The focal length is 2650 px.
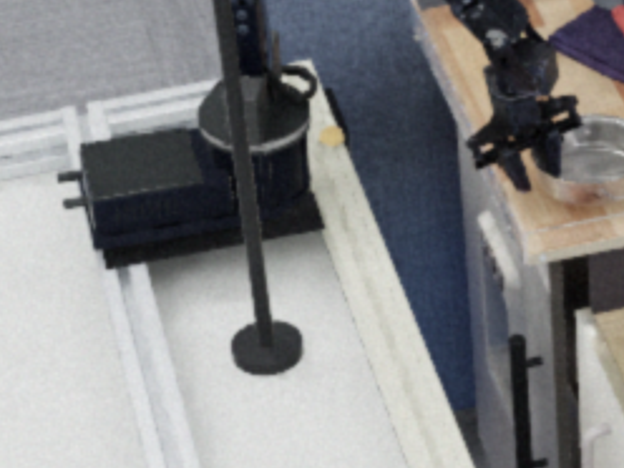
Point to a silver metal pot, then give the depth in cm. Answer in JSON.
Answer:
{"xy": [600, 144], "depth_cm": 231.3}

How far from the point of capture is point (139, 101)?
8.022 feet

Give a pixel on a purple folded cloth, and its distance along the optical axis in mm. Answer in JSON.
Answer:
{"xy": [597, 28], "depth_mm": 2456}

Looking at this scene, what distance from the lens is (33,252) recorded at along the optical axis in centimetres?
233.8

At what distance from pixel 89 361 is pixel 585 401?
43.4 centimetres

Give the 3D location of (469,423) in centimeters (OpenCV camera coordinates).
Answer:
(16.9, 20.4, 284.7)

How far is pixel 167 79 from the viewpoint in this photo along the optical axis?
3.449m

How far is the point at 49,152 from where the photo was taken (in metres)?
2.437

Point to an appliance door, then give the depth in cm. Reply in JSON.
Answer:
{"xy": [532, 303], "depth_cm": 233.8}

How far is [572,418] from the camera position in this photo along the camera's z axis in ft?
9.176

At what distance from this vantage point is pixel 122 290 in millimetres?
2217

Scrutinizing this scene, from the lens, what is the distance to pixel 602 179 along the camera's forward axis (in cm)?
227.5

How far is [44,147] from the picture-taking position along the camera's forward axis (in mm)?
2420

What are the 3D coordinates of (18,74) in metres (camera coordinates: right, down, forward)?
(-0.387, -0.211, 3.493)
